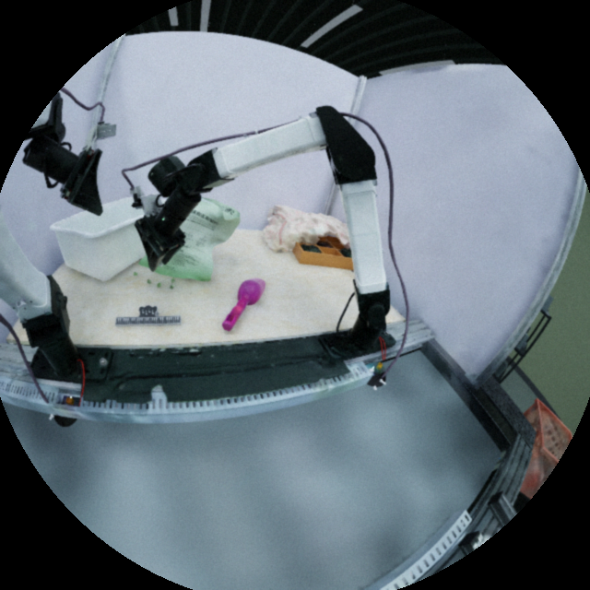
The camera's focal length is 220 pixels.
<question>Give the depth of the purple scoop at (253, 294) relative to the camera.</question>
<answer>about 49.5 centimeters</answer>
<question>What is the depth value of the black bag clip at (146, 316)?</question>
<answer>about 36.4 centimeters</answer>
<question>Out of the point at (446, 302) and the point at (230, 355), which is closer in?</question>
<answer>the point at (230, 355)</answer>
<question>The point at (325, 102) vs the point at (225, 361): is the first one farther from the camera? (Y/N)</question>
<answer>Y</answer>
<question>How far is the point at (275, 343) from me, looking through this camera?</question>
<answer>about 42.0 centimeters</answer>
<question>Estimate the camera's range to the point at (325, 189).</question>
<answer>about 104.4 centimeters</answer>
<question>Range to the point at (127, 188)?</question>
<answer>about 66.4 centimeters</answer>
